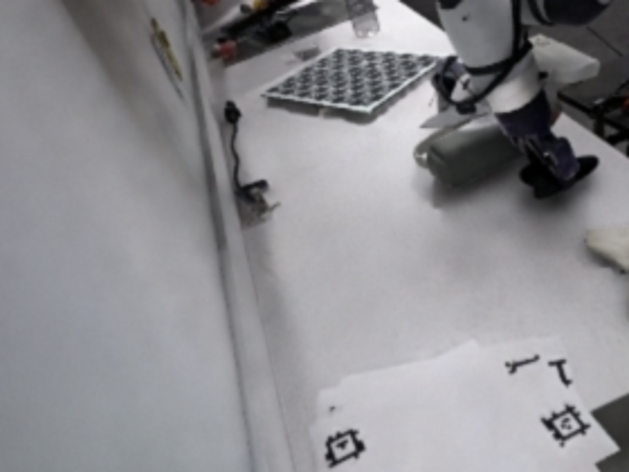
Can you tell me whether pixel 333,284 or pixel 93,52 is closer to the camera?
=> pixel 93,52
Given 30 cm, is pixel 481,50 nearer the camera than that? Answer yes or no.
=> no
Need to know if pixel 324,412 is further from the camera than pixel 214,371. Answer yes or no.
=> yes
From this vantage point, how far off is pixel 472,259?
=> 83.6 cm
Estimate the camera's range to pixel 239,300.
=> 79.9 cm
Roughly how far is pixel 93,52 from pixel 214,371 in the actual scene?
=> 36.6 cm
